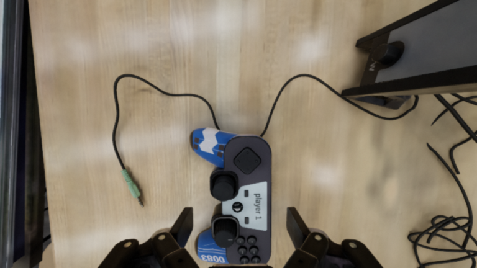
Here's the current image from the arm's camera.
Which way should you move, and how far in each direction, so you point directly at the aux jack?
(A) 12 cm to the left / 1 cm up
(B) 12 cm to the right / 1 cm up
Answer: A
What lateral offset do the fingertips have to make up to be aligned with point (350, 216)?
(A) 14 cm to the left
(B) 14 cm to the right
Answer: B
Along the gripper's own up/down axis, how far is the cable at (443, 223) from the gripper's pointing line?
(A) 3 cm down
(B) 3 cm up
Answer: A
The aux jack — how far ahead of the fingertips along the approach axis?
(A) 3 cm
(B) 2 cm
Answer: A
